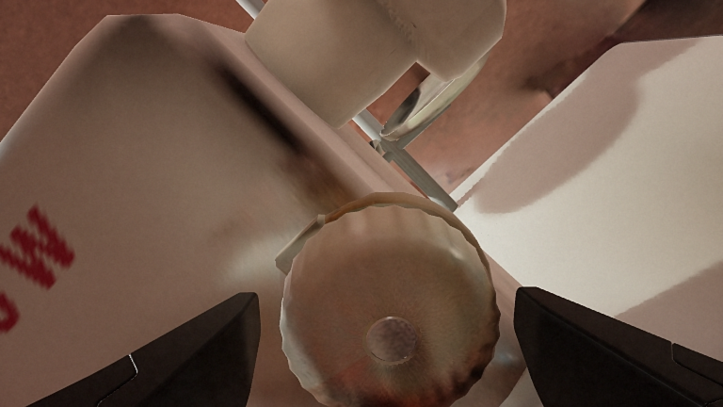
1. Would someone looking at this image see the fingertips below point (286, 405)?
no
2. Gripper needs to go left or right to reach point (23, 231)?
left
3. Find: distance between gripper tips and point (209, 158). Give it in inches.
2.1 inches
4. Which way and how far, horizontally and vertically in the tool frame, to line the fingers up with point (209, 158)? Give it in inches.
left 1.6 inches, then up 1.3 inches
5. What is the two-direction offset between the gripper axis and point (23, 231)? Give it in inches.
left 3.5 inches, then up 0.6 inches
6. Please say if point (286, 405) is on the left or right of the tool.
left
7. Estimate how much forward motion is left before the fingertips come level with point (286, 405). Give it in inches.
0.3 inches
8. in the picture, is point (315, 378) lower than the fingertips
yes
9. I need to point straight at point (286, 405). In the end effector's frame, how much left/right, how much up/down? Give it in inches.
left 1.0 inches, then down 1.2 inches
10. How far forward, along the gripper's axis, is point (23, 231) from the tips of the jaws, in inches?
0.6 inches
